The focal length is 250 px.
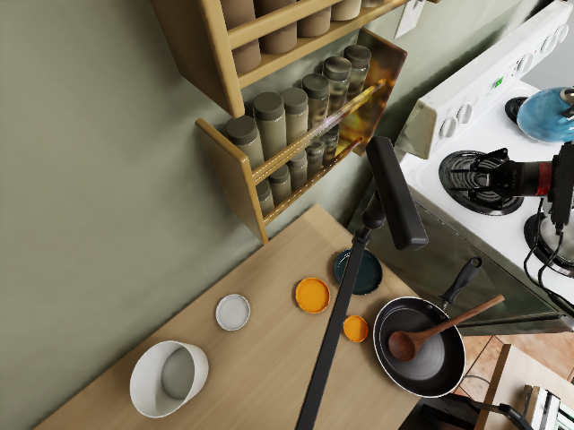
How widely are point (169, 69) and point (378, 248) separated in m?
1.052

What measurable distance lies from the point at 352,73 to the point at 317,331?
0.557 m

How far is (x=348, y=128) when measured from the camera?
0.536 metres

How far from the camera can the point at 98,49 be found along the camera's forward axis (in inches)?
7.73

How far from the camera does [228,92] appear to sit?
0.626ft

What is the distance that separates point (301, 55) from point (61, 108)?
22.1 cm

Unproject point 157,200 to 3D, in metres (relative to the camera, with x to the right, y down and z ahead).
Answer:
(-0.182, -0.021, 0.345)

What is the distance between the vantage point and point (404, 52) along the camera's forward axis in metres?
0.361

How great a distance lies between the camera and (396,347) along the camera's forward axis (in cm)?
58.0

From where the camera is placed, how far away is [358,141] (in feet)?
1.672

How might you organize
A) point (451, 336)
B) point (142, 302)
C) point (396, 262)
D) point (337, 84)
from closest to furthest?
point (337, 84), point (142, 302), point (451, 336), point (396, 262)

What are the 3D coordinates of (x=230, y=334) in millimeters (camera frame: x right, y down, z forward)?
(-140, 294, 603)

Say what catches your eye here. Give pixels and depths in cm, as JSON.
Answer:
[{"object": "blue kettle", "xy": [544, 109], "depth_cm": 77.4}, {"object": "black frying pan", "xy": [411, 314], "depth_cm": 61.9}, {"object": "stove knob", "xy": [448, 131], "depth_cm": 61.2}, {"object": "white dish", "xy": [238, 316], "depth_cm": 62.0}, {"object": "white tub", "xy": [176, 364], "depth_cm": 57.2}, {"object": "small orange round container", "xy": [356, 331], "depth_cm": 60.2}]

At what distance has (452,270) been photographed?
0.826 m

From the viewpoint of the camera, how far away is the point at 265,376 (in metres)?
0.562

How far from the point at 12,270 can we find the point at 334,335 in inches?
16.37

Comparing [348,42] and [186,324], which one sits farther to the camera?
[186,324]

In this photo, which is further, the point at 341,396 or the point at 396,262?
the point at 396,262
